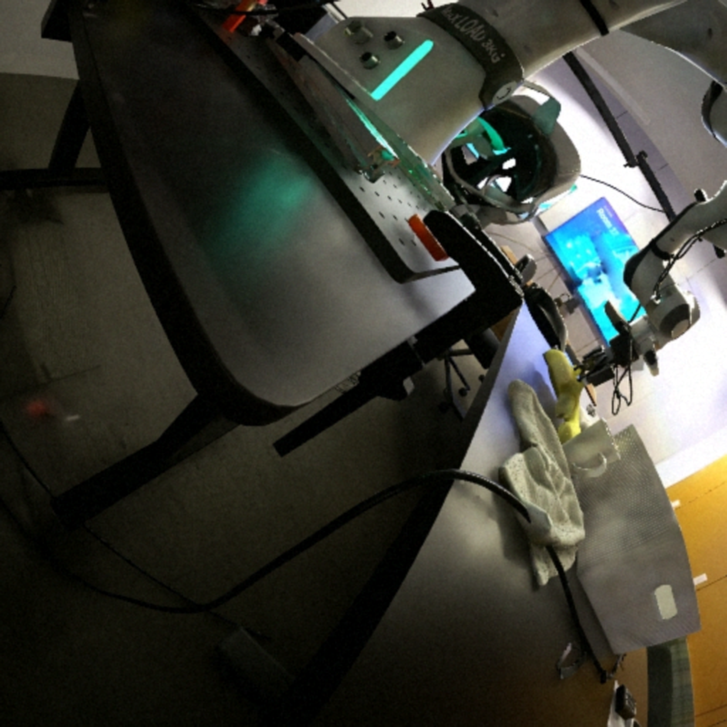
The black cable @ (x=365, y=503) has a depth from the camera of 0.263 m.
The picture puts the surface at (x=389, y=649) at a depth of 0.143 m.
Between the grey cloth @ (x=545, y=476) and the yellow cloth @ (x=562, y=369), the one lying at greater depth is the yellow cloth.
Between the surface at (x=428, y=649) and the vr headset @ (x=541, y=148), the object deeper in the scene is the vr headset @ (x=541, y=148).
